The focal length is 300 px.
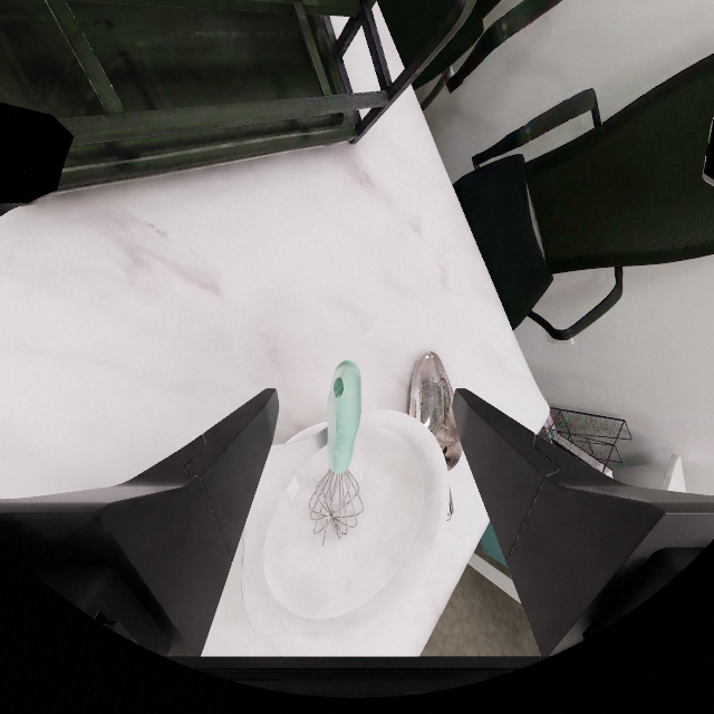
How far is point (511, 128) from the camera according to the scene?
104.6cm

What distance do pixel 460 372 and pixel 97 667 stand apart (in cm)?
54.7

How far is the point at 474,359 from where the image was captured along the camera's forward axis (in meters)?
0.543

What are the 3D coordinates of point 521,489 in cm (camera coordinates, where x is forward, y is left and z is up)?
(7.8, -4.3, -3.5)

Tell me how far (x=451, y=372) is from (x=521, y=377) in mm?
227

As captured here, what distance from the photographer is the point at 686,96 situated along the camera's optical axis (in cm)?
67.7

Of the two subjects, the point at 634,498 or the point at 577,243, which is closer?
the point at 634,498

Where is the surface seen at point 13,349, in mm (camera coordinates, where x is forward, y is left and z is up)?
(232, 269, 6)

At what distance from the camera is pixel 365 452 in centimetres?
38.4

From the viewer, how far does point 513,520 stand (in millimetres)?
82

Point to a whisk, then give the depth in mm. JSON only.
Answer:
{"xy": [345, 427], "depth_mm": 196}

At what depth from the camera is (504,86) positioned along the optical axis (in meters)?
0.987

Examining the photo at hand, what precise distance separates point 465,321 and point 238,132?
0.420 m

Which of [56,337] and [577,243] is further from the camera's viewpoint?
[577,243]

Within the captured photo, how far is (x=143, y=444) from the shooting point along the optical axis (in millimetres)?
280

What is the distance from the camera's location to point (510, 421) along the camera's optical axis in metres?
0.092

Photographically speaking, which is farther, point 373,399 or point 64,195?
point 373,399

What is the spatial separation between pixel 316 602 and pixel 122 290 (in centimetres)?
34.3
